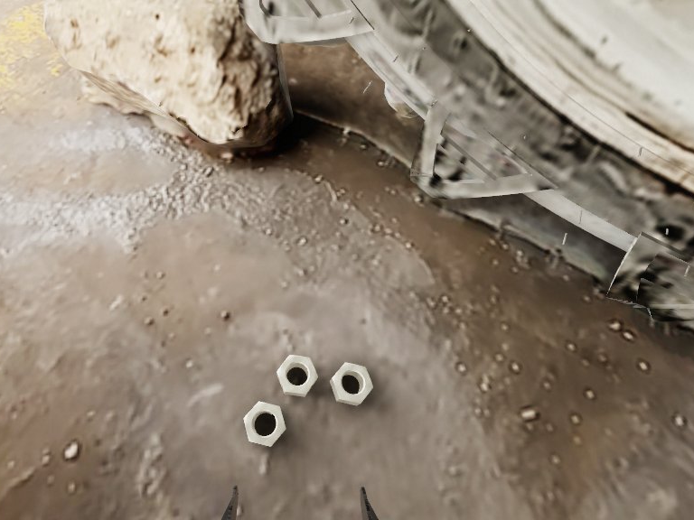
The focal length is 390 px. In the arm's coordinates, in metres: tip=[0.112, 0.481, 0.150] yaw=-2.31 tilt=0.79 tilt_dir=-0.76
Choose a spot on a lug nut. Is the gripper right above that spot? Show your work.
Lug nut: pixel (287, 387)
Spot straight below the gripper: (291, 468)
Error right in the image ≈ -0.002 m
Error up in the image ≈ 0.039 m
Image right, in the arm's axes = (cos(yaw), sin(yaw)) = (cos(-2.31), sin(-2.31)) = (-0.674, -0.739)
Image up, in the arm's axes = (-sin(yaw), cos(yaw)) = (0.739, -0.674)
Move = error right × image right + error up × image up = -0.002 × (-0.674, -0.739) + 0.039 × (0.739, -0.674) = (0.030, -0.025) m
Target = tip + move = (0.112, 0.481) + (0.030, -0.025) = (0.142, 0.456) m
Length of the move = √(0.030² + (-0.025)²) = 0.039 m
Lined up (within 0.02 m)? 0.039 ≥ 0.02, so no
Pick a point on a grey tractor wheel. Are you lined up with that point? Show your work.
Grey tractor wheel: pixel (601, 174)
Spot straight below the gripper: (291, 468)
Error right in the image ≈ 0.150 m
Error up in the image ≈ 0.131 m
Image right, in the arm's axes = (cos(yaw), sin(yaw)) = (cos(-2.31), sin(-2.31)) = (-0.674, -0.739)
Image up, in the arm's axes = (-sin(yaw), cos(yaw)) = (0.739, -0.674)
Move = error right × image right + error up × image up = 0.150 × (-0.674, -0.739) + 0.131 × (0.739, -0.674) = (-0.004, -0.199) m
Target = tip + move = (0.112, 0.481) + (-0.004, -0.199) = (0.108, 0.282) m
Length of the move = √((-0.004)² + (-0.199)²) = 0.199 m
Lined up (within 0.02 m)? 0.199 ≥ 0.02, so no
